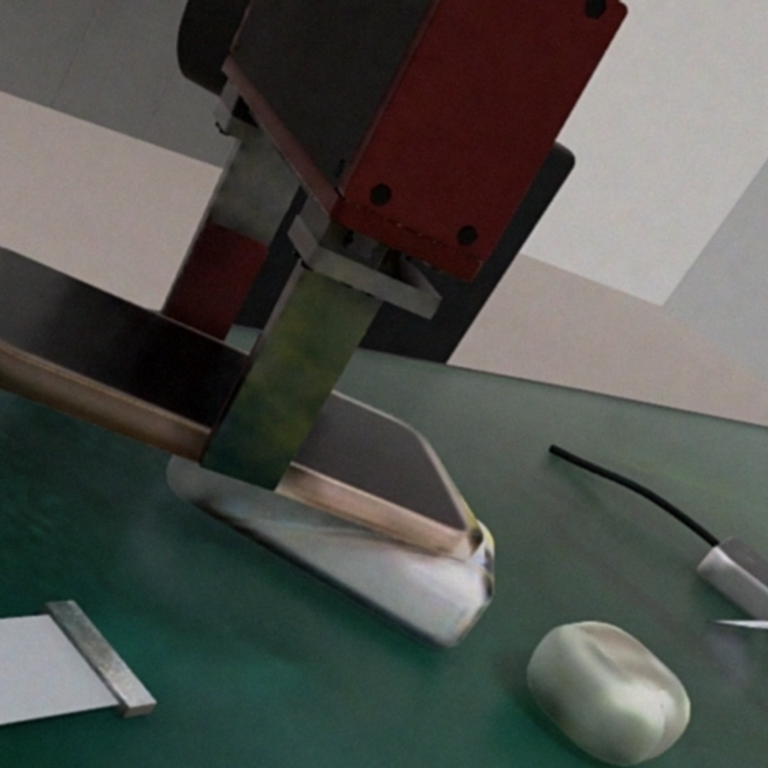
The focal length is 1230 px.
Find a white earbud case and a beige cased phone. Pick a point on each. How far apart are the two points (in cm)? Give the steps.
White earbud case: pixel (587, 701), depth ~ 40.6 cm
Beige cased phone: pixel (134, 359), depth ~ 37.6 cm
Difference in the image plane ~ 18.1 cm
Depth difference = 40.6 - 37.6 = 3.0 cm
Distance = sqrt(difference in the image plane**2 + depth difference**2) = sqrt(18.1**2 + 3.0**2) = 18.3 cm
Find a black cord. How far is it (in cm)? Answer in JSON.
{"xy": [694, 529], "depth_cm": 71.5}
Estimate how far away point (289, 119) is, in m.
0.34
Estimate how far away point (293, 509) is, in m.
0.40
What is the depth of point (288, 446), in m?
0.35
